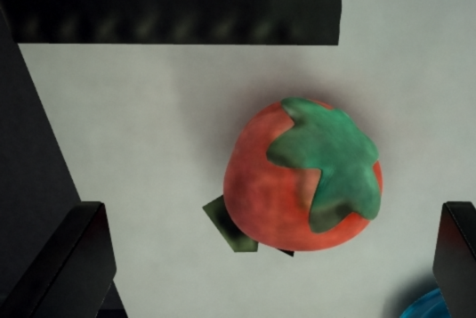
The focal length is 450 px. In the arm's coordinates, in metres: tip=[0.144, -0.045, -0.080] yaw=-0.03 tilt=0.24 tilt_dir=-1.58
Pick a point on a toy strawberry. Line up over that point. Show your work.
Toy strawberry: at (303, 158)
Spot straight below the gripper: (275, 195)
Error right in the picture ≈ 0.008 m
Error up in the picture ≈ 0.009 m
Picture right, in the arm's axes = (cos(yaw), sin(yaw)) = (cos(-0.03), sin(-0.03)) = (1.000, -0.030)
Picture up, in the arm's axes = (-sin(yaw), cos(yaw)) = (0.030, 1.000)
Move = error right × picture right + error up × picture up = 0.008 × (1.000, -0.030) + 0.009 × (0.030, 1.000) = (0.008, 0.009) m
Goal = tip + move = (0.144, -0.045) + (0.008, 0.009) = (0.152, -0.036) m
Length of the move = √(0.008² + 0.009²) = 0.012 m
Lined up already (within 0.02 m)? 0.012 < 0.02, so yes
